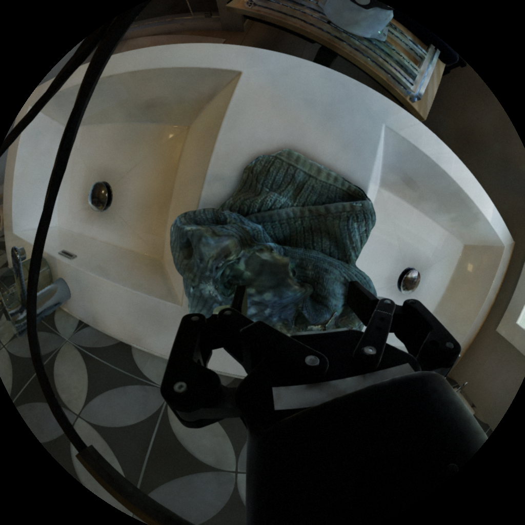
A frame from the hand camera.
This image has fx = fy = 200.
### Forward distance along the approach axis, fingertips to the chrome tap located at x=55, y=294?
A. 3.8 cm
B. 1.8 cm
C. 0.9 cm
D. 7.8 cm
A

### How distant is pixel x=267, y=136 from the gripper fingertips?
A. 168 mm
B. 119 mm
A

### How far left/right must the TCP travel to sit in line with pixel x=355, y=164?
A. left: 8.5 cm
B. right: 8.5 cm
B

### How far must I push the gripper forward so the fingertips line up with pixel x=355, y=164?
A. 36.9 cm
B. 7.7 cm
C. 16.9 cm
B

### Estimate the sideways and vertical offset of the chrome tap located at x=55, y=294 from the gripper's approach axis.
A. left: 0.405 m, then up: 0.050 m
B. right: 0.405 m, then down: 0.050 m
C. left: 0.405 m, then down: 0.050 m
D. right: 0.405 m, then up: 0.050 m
C

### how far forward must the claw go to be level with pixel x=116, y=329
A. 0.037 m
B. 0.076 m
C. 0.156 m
B

